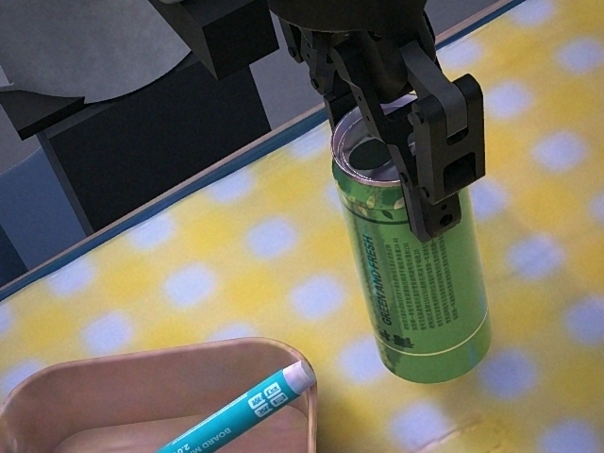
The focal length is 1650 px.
The distance from the camera to pixel (168, 183) exceeds that to pixel (175, 429) by 25.7cm.
From the viewpoint of this photo, pixel (115, 124) is 107.2cm away.
The range from the camera to pixel (505, 40) is 101.3cm.
